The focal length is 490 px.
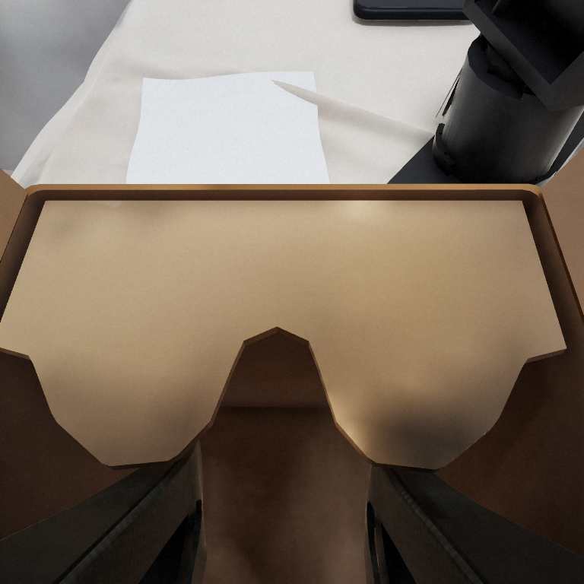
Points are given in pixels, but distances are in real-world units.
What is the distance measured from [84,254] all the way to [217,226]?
0.026 meters

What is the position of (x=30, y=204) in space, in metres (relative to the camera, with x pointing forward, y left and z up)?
(0.101, 0.054, 0.018)

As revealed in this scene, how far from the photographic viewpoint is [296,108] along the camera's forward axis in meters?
0.324

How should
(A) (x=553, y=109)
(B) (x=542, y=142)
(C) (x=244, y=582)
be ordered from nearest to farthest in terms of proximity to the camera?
1. (C) (x=244, y=582)
2. (A) (x=553, y=109)
3. (B) (x=542, y=142)

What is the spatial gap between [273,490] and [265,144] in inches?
8.03

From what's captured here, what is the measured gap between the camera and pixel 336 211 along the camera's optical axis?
0.329ft

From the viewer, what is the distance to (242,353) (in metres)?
0.168

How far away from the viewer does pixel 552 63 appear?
0.210m

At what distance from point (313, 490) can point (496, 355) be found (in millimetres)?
138

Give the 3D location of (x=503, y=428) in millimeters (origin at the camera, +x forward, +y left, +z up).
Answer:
(115, -50, -32)

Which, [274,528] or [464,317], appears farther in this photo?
[274,528]

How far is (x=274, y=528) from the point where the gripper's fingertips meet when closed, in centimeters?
10.8

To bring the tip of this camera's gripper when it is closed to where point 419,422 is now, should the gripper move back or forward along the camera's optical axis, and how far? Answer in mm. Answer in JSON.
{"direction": "back", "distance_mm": 24}

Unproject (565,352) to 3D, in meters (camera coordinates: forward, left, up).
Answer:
(0.088, -0.049, -0.011)

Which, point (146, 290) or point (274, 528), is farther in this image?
point (274, 528)

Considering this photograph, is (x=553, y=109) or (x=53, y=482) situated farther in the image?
(x=553, y=109)

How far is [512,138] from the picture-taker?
23.6cm

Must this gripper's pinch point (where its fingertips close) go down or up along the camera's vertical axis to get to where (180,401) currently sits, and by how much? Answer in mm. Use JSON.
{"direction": "up", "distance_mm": 19}

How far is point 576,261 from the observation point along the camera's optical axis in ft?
0.281

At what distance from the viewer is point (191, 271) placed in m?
0.092

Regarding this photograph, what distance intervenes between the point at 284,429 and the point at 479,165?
169mm

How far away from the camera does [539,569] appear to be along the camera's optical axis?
0.047 m

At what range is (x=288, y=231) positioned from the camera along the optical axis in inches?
3.83

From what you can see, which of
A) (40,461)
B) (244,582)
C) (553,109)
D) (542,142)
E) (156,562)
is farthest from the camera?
(542,142)

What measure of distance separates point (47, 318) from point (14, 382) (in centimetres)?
2.0

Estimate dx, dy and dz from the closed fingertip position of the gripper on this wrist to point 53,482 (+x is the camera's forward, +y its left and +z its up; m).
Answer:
(0.012, 0.052, -0.007)
